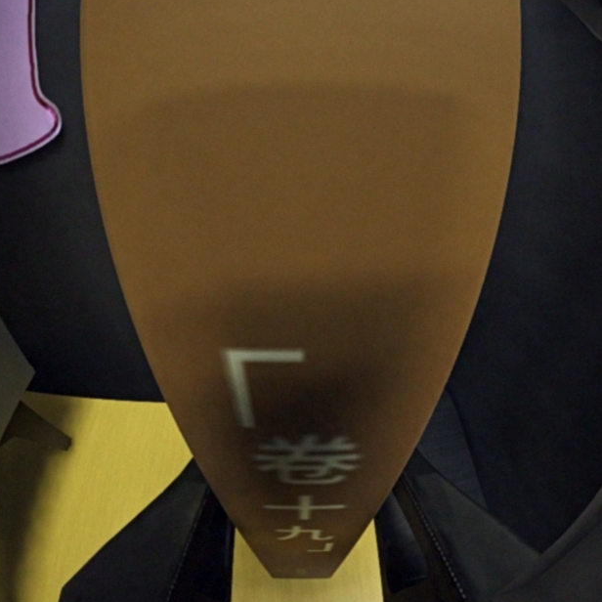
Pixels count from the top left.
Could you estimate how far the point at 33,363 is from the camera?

about 44.9 cm

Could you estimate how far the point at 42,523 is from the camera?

about 20.7 cm

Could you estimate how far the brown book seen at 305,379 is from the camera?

about 3.9 cm

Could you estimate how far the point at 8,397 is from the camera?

about 19.6 cm

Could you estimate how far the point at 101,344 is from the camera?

about 48.1 cm

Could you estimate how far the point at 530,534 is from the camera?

about 53.2 cm

